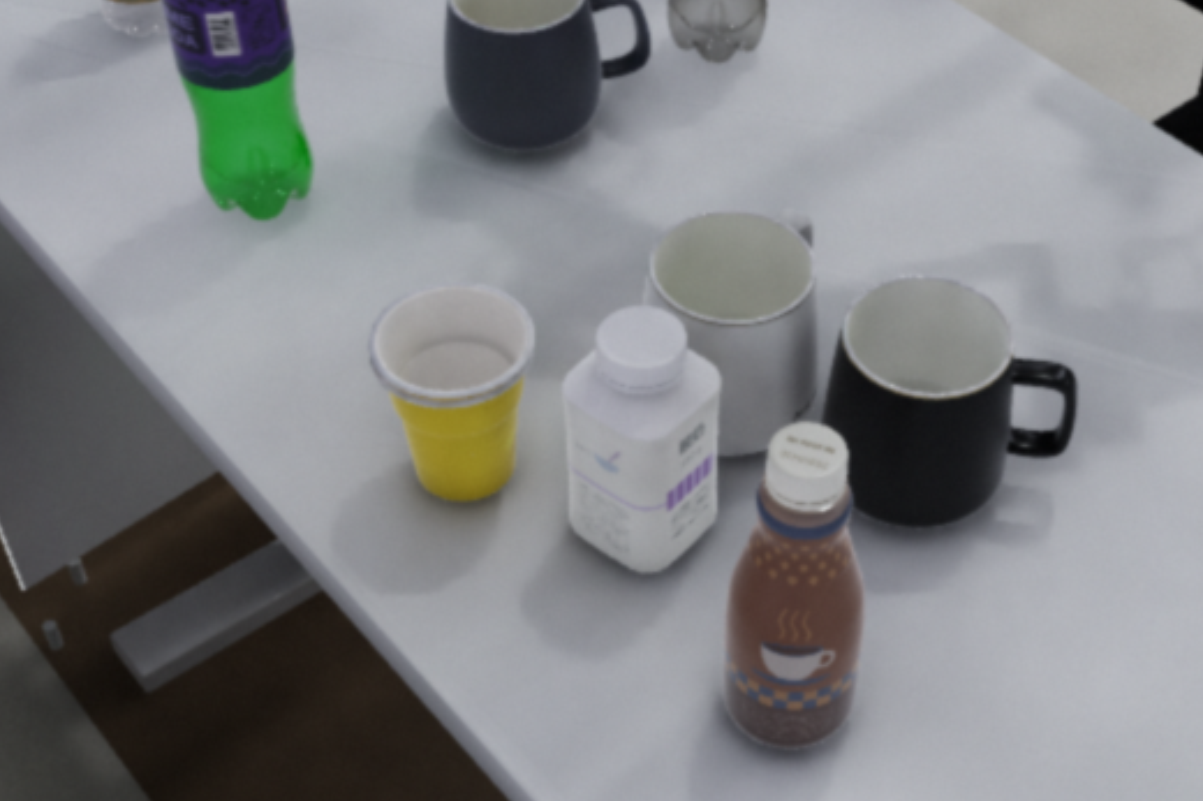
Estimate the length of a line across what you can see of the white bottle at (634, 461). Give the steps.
Real span ≈ 6.8 cm
Edge pixels: (569, 463), (716, 459)
Span in pixels = √((716 − 569)² + (463 − 459)²) = 147 px
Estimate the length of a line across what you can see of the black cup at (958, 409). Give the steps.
Real span ≈ 12.0 cm
Edge pixels: (828, 383), (1073, 432)
Span in pixels = √((1073 − 828)² + (432 − 383)²) = 250 px
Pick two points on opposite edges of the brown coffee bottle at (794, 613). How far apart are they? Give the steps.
Real span ≈ 5.7 cm
Edge pixels: (726, 606), (865, 621)
Span in pixels = √((865 − 726)² + (621 − 606)²) = 140 px
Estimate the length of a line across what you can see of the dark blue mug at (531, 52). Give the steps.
Real span ≈ 12.7 cm
Edge pixels: (444, 52), (649, 52)
Span in pixels = 649 − 444 = 205 px
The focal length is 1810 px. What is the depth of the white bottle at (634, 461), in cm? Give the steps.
Depth = focal length × real span ÷ span in pixels = 1810 × 6.8 ÷ 147 = 83.7 cm
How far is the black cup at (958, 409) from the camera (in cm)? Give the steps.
Depth = focal length × real span ÷ span in pixels = 1810 × 12.0 ÷ 250 = 86.9 cm
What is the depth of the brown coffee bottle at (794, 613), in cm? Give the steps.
Depth = focal length × real span ÷ span in pixels = 1810 × 5.7 ÷ 140 = 73.7 cm
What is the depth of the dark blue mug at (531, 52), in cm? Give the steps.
Depth = focal length × real span ÷ span in pixels = 1810 × 12.7 ÷ 205 = 112.1 cm
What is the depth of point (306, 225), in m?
1.01
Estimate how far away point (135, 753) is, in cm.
156.2
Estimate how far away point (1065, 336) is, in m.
0.98
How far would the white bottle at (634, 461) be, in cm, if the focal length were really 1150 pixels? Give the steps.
Depth = focal length × real span ÷ span in pixels = 1150 × 6.8 ÷ 147 = 53.2 cm
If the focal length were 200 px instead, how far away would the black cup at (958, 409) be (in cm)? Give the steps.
Depth = focal length × real span ÷ span in pixels = 200 × 12.0 ÷ 250 = 9.6 cm
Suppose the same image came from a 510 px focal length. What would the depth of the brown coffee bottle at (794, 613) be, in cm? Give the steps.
Depth = focal length × real span ÷ span in pixels = 510 × 5.7 ÷ 140 = 20.8 cm
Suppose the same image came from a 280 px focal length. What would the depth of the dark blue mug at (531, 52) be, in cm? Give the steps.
Depth = focal length × real span ÷ span in pixels = 280 × 12.7 ÷ 205 = 17.3 cm
